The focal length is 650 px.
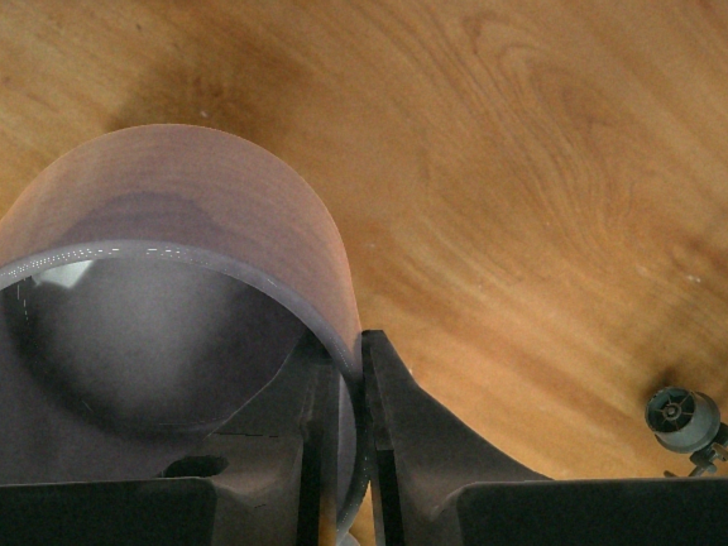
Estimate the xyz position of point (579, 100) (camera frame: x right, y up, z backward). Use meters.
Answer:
(0.094, 0.076, -0.293)

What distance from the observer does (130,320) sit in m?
0.19

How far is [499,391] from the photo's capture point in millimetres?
343

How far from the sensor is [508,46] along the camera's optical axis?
0.27 m

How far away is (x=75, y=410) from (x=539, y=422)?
0.25m

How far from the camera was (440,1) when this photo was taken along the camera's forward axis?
0.851 feet

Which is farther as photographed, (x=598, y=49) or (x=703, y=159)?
(x=703, y=159)

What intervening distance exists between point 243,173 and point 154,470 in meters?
0.10

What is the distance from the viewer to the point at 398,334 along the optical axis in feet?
1.03

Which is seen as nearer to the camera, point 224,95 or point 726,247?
point 224,95

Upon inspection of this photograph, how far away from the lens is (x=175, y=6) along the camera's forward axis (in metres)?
0.23

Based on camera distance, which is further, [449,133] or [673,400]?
[673,400]

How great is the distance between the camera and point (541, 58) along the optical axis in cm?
28.0

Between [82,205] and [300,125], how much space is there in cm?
15.3

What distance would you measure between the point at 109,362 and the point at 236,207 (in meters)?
0.09

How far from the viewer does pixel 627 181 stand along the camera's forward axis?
1.036 feet

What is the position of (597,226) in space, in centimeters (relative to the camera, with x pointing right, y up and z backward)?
(11.1, 2.2, -32.1)
